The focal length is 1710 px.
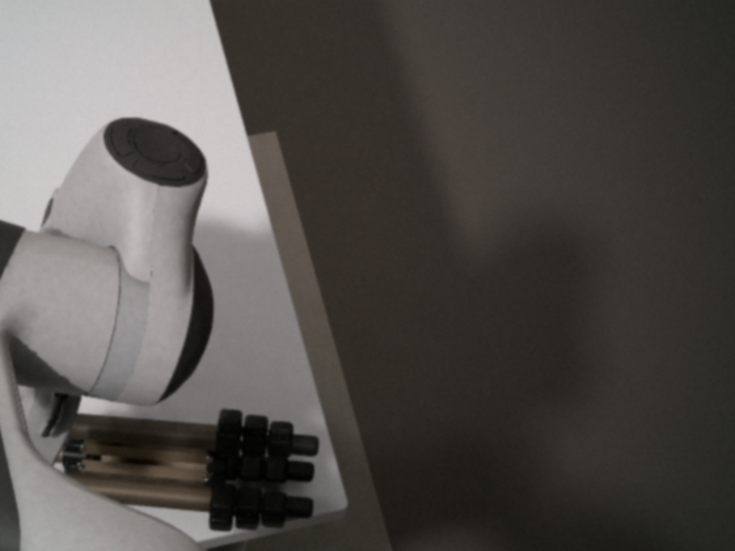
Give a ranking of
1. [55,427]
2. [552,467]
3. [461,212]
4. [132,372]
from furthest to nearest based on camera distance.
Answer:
[461,212]
[552,467]
[55,427]
[132,372]

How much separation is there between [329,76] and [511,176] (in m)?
0.291

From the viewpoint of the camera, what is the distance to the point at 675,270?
2324mm

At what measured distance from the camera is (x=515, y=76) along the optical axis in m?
2.433

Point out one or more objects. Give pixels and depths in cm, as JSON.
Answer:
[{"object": "tripod", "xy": [132, 474], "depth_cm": 135.2}]

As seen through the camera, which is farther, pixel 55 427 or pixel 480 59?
pixel 480 59

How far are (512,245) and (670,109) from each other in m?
0.329

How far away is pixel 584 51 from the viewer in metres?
2.465

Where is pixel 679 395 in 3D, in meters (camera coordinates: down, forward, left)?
(0.157, 2.242, -0.406)

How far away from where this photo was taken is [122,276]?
1.048 metres

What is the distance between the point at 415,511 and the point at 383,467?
6.8 centimetres

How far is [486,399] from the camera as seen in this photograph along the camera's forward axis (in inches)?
86.94

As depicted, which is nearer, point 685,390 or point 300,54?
point 685,390

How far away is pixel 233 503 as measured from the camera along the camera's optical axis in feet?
4.412

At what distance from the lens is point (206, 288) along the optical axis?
109.6cm

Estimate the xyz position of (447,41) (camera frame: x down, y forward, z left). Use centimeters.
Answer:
(-33.5, 244.6, -11.4)

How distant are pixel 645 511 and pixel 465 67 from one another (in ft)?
2.236

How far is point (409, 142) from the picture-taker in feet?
7.759
